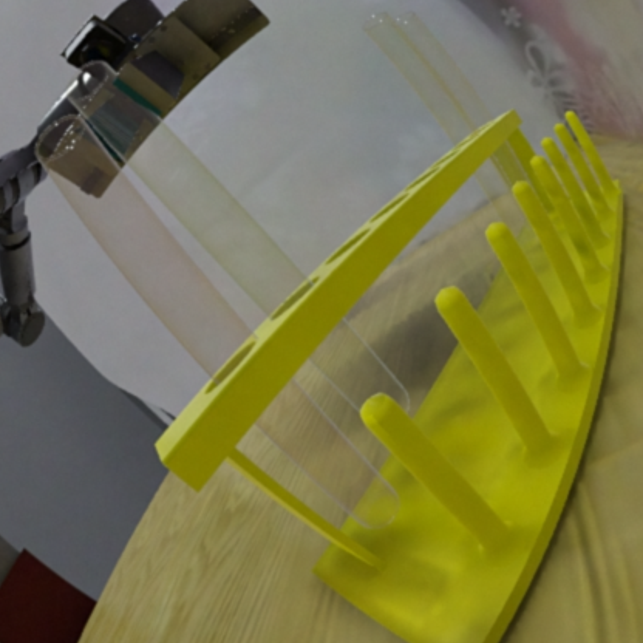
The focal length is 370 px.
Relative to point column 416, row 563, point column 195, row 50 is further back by 5.4 centimetres.
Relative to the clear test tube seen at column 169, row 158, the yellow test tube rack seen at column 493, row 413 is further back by 2.3 centimetres.
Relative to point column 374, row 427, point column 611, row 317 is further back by 5.6 centimetres.
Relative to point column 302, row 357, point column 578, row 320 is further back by 2.2 centimetres.
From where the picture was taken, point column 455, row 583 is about 7.9 centimetres away.
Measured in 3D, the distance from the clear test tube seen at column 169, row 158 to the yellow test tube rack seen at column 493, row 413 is 14.2 centimetres.
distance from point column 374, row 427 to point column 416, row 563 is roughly 6.5 centimetres
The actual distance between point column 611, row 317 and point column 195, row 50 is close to 23.0 centimetres.
